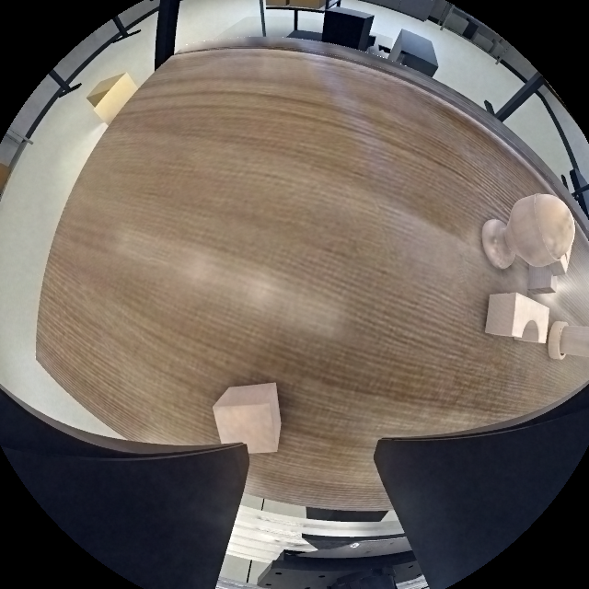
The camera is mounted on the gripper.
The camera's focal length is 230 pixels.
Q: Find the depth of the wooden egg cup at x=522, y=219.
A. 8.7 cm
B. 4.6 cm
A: A
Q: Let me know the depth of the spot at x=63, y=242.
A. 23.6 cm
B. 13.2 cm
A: B
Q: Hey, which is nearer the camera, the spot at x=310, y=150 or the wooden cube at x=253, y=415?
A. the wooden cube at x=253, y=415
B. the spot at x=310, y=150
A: A
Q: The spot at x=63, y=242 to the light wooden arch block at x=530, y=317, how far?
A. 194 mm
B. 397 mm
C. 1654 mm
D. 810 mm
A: B
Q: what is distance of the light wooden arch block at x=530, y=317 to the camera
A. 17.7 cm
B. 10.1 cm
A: B
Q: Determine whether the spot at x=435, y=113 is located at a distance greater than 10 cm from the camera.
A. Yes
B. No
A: A
